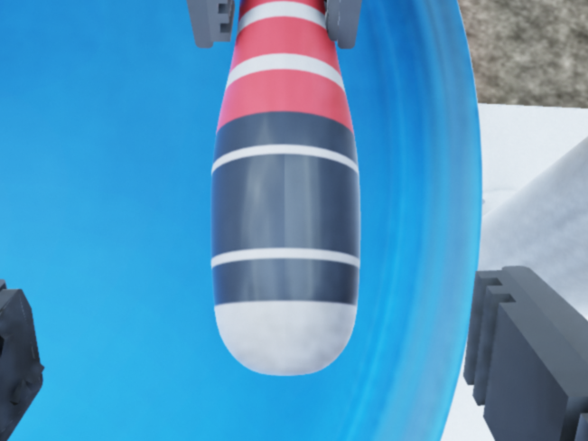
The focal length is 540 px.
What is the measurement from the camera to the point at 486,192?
2.686 ft

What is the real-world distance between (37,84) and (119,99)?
0.032m

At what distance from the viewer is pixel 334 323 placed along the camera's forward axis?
0.315ft

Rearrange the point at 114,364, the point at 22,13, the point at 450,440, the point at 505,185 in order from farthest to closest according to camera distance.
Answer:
the point at 505,185 → the point at 450,440 → the point at 22,13 → the point at 114,364

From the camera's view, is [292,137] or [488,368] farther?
[292,137]

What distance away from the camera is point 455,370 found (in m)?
0.213

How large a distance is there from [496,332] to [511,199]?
2.043 ft

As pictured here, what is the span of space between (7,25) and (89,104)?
0.155ft

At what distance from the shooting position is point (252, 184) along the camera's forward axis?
9.7 centimetres

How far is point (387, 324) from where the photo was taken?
226 mm

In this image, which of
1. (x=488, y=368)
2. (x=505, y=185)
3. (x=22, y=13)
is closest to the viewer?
(x=488, y=368)

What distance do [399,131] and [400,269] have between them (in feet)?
0.207

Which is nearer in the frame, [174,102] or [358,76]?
[174,102]

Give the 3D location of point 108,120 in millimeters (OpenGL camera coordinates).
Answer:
(-75, 40, -222)

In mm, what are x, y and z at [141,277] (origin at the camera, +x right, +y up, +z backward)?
(-59, -22, -213)

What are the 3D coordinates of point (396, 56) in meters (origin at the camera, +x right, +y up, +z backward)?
(0.047, 0.076, -0.251)

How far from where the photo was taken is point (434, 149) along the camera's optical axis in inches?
9.43

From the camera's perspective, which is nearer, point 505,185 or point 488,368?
point 488,368

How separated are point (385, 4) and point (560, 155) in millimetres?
702

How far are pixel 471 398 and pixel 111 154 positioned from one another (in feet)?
2.200

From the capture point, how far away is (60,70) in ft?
0.735

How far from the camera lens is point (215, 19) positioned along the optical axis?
0.110 m

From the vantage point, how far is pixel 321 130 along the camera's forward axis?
3.97 inches
